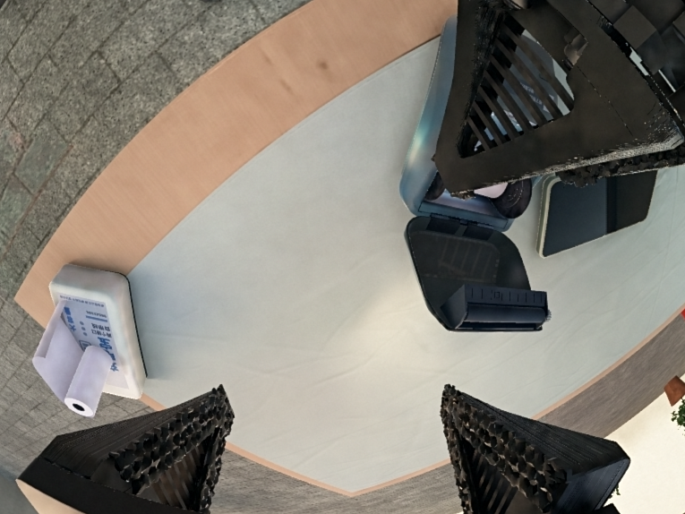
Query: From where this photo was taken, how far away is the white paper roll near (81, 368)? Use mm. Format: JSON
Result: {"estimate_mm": 207}
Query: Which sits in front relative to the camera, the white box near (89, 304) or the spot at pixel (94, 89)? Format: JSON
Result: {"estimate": "white box near (89, 304)"}
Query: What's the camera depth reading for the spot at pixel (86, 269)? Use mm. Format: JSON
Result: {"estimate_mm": 213}
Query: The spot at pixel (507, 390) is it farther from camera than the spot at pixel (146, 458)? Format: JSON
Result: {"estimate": true}
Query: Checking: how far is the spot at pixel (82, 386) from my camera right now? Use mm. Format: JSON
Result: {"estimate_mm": 195}
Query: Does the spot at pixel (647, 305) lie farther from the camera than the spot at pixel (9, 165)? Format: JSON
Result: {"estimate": false}
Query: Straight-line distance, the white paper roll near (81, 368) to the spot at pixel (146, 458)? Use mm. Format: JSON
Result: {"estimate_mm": 224}
